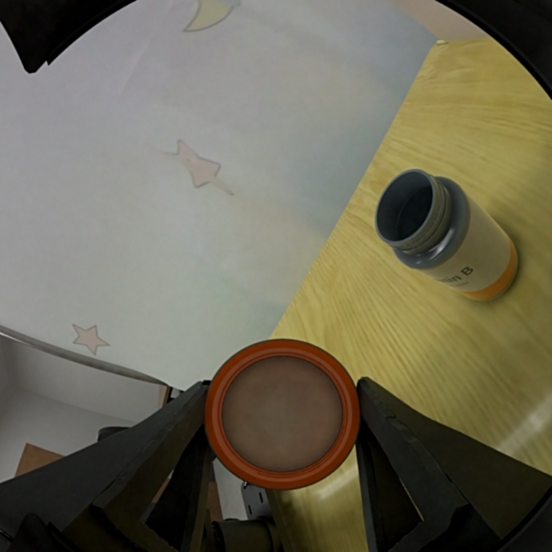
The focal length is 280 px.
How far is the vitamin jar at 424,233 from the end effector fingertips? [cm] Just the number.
8.6

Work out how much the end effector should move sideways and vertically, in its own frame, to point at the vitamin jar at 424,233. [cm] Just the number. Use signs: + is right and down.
(5.9, -5.0)

